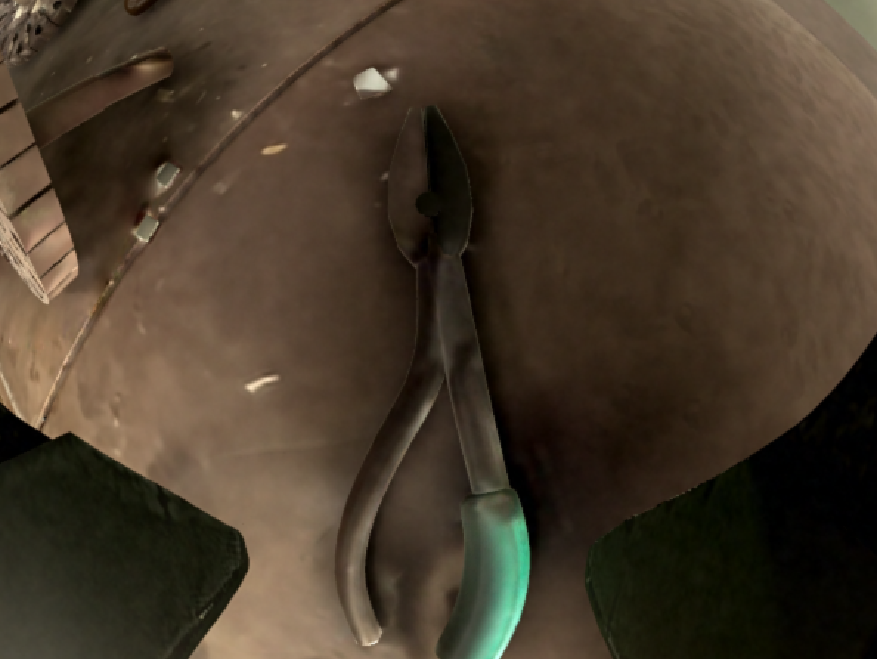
### In 3D, how far are the fingertips from the pliers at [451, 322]? In millimetres, please. Digits only.
57

### In 3D, how far are the fingertips from the small white scrap at [366, 83]? In millimetres, please. Digits only.
146

### In 3D, how far are the fingertips from the spot at [629, 384]? In millimetres, please. Digits only.
80

